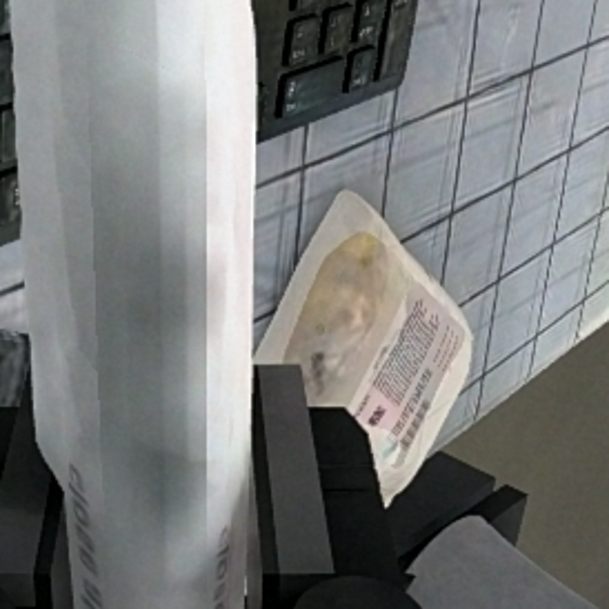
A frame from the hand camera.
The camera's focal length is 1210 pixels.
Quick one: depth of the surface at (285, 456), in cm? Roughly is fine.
It's 13 centimeters away.
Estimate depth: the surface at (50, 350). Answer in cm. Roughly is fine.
Depth: 11 centimeters.
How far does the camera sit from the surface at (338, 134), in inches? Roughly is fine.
18 inches or so.
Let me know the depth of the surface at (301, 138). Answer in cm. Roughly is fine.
44 centimeters, roughly.
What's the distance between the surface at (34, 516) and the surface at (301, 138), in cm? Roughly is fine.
Looks like 34 centimeters.
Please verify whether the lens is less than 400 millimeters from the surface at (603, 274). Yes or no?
No
